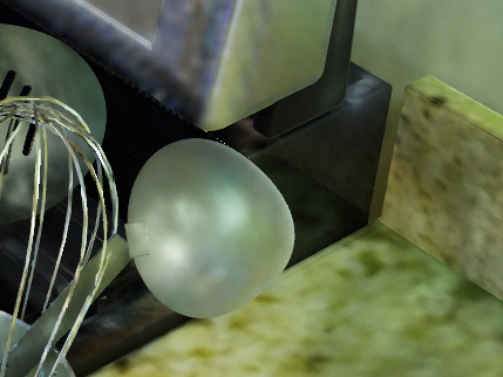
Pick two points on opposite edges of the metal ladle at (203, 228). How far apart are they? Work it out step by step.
Physical size ≈ 7.1 cm
Endpoints: (181, 314), (226, 146)
Size in pixels = sqrt((226 - 181)^2 + (314 - 146)^2) = 174 px
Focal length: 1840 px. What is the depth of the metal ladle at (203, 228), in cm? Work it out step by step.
Distance = focal length * physical size / size in pixels = 1840 * 7.1 / 174 = 75.1 cm
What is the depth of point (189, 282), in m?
0.698
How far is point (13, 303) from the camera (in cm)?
104.0
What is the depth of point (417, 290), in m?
1.037
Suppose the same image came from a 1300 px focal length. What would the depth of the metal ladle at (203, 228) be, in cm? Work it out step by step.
Distance = focal length * physical size / size in pixels = 1300 * 7.1 / 174 = 53.0 cm
